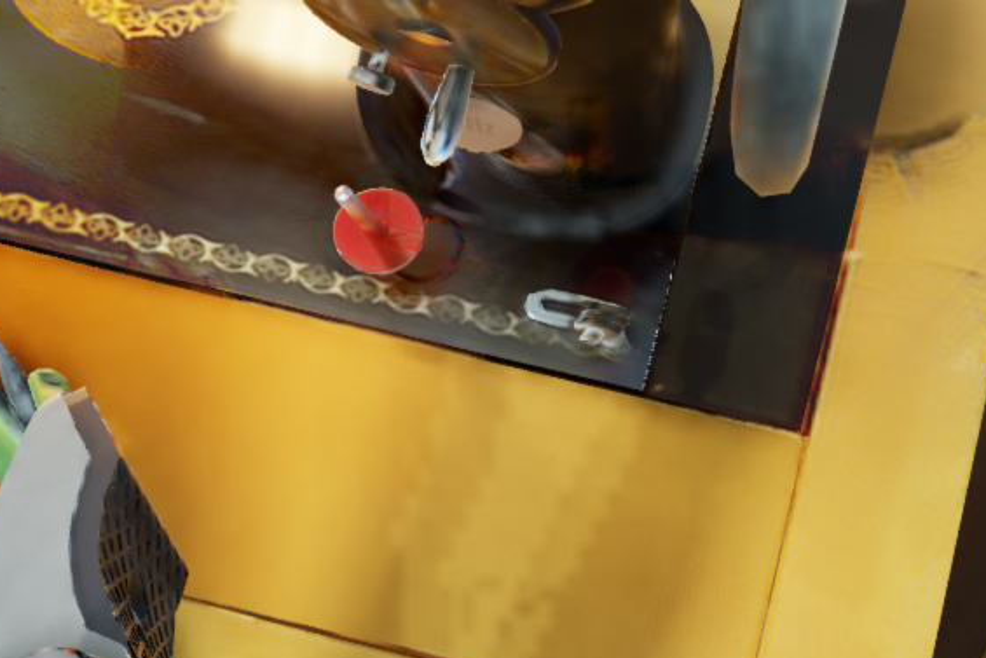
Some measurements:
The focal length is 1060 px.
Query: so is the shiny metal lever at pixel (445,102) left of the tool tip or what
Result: yes
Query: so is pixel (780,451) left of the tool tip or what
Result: no
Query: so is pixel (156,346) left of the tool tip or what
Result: yes
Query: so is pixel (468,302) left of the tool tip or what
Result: yes
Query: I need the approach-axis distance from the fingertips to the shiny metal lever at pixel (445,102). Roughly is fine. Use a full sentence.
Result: Along the gripper's pointing direction, the shiny metal lever at pixel (445,102) lies ahead of the fingertips by 10 centimetres.
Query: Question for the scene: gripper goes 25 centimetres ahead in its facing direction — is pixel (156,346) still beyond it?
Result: no
